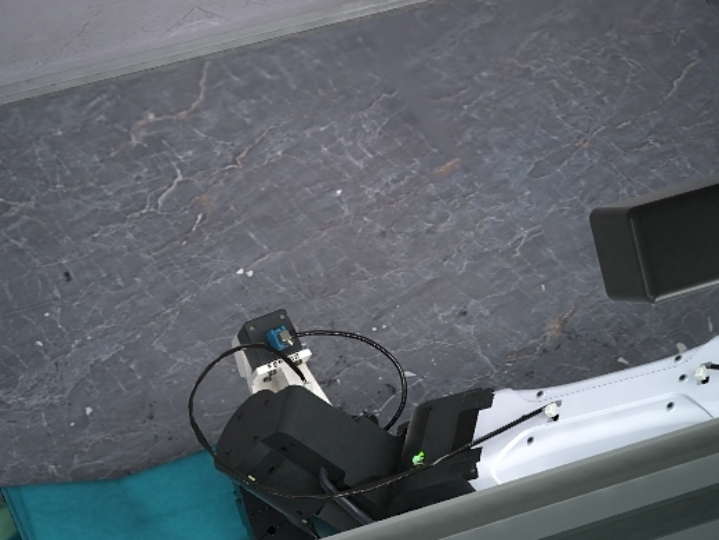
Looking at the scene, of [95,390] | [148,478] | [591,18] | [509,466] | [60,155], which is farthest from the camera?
[591,18]

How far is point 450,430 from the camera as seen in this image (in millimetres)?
1524

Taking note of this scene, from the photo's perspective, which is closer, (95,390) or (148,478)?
(148,478)

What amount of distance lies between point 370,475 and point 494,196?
528mm

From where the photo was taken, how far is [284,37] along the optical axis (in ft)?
7.045

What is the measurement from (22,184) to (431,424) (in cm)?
57.5

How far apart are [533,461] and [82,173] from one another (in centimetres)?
64.4

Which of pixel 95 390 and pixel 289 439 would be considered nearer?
pixel 289 439

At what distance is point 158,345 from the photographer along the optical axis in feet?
6.307

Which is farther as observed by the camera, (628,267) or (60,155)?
(60,155)

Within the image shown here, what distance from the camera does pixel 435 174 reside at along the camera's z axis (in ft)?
6.713

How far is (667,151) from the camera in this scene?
6.830 ft

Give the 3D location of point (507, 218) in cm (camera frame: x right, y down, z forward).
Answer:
(11.3, -3.9, 202.5)

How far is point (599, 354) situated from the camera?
6.408 feet

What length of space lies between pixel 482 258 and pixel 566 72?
0.687 ft

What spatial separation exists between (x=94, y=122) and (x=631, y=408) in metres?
0.723

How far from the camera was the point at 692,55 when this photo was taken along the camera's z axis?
214.8 centimetres

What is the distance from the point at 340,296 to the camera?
196.5 cm

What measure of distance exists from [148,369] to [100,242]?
12.2 cm

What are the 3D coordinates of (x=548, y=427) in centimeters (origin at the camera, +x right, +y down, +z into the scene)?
(10.6, 8.8, 147.8)

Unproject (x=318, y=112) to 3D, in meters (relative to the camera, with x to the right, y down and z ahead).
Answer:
(-0.033, -0.124, 2.075)

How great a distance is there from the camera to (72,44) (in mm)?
2086

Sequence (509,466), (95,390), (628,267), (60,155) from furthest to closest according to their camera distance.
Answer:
(60,155)
(95,390)
(509,466)
(628,267)
